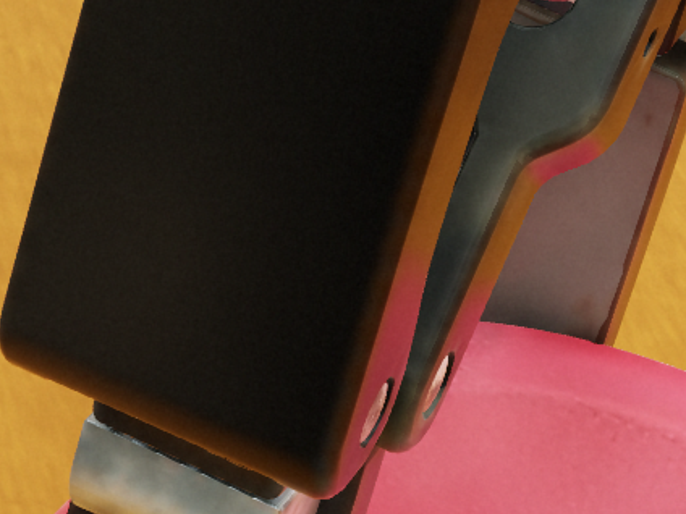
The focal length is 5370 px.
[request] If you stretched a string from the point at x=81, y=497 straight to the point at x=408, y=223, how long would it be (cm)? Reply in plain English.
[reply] Taking depth into account, the point at x=81, y=497 and the point at x=408, y=223 are 4.8 cm apart.
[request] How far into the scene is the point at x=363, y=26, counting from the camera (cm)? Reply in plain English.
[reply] In camera coordinates, the point at x=363, y=26 has a depth of 36.4 cm.
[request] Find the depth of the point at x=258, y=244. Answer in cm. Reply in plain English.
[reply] Looking through the camera, the point at x=258, y=244 is about 37.4 cm away.
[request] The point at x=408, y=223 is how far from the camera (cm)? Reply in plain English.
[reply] From the lens, the point at x=408, y=223 is about 37.0 cm away.
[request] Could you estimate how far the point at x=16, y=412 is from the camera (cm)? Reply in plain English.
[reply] The point at x=16, y=412 is at a depth of 71.1 cm.
